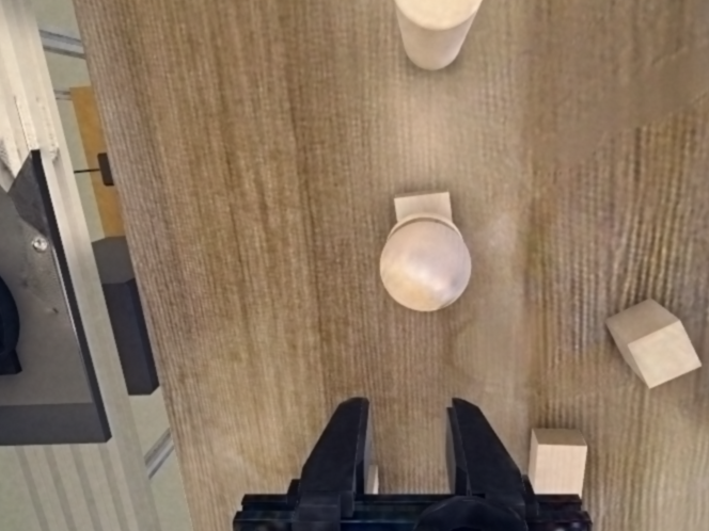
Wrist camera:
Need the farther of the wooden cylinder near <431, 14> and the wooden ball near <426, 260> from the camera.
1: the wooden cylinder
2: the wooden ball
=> 2
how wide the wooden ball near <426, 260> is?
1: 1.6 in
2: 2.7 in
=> 1
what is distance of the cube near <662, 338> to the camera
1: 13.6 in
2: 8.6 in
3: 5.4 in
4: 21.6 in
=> 2
